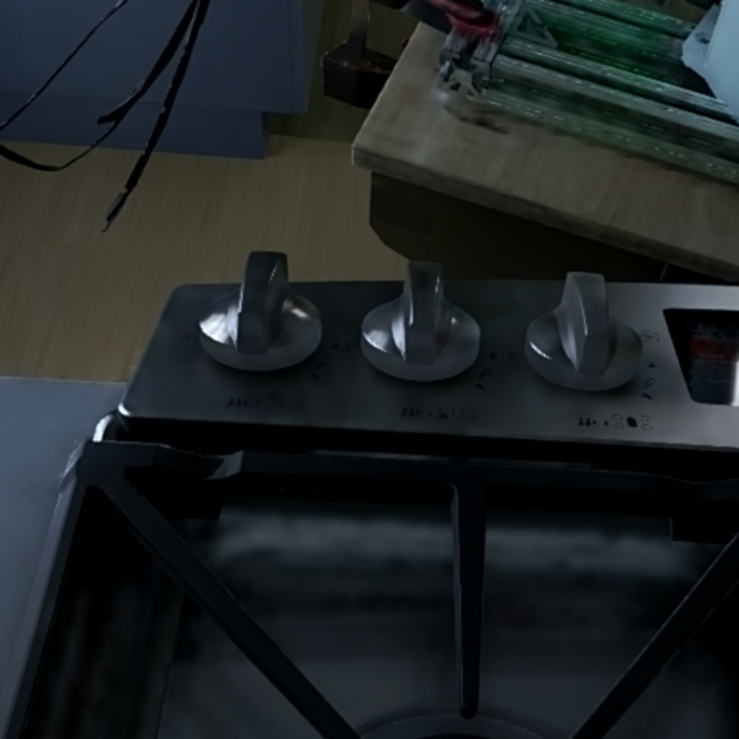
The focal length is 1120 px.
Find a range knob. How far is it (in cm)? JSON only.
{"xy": [259, 330], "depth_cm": 44.9}
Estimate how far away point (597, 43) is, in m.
0.860
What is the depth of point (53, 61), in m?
1.689
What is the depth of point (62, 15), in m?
1.626
